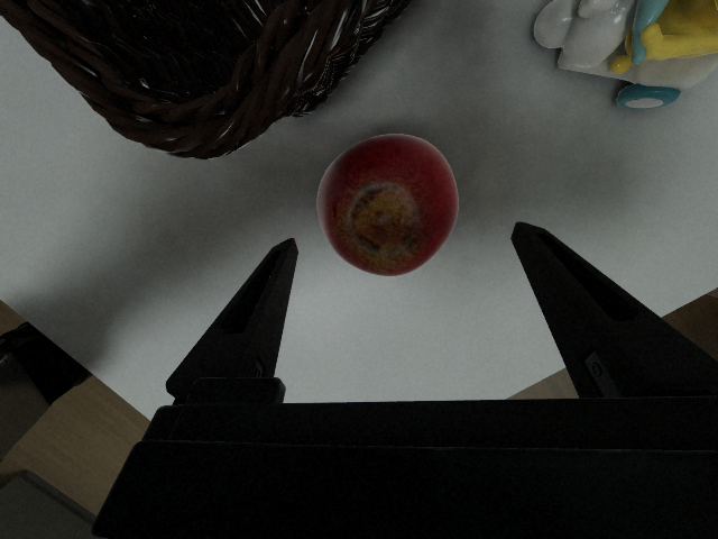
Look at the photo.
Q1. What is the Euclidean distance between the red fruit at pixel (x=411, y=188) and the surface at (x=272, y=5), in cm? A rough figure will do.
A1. The estimated distance from the surface at (x=272, y=5) to the red fruit at pixel (x=411, y=188) is 13 cm.

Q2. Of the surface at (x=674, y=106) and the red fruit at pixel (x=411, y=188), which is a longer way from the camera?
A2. Checking the surface at (x=674, y=106) against the red fruit at pixel (x=411, y=188), the farther from the camera turns out to be the surface at (x=674, y=106).

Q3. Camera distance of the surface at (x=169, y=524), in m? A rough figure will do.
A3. The distance from the camera to the surface at (x=169, y=524) is 0.04 m.

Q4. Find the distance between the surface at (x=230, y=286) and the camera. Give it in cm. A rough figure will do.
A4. From where the picture was taken, the surface at (x=230, y=286) is about 22 cm away.

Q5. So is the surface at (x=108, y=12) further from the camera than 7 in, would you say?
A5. no

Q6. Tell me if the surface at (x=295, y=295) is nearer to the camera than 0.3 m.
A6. yes

